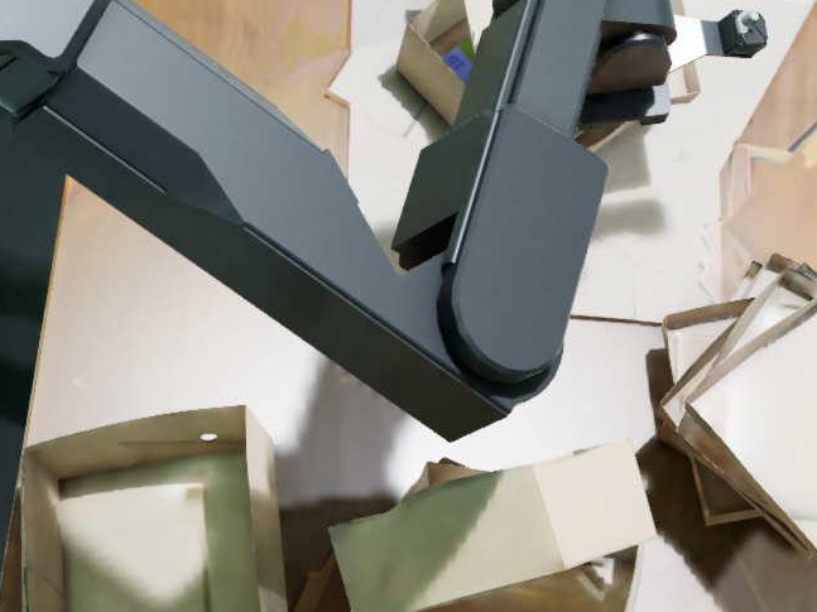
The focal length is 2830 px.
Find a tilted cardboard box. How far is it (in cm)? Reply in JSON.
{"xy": [480, 549], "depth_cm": 173.9}
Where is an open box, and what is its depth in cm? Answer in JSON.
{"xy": [155, 519], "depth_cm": 188.6}
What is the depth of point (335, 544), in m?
1.78
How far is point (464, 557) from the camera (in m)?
1.74
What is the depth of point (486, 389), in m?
1.63
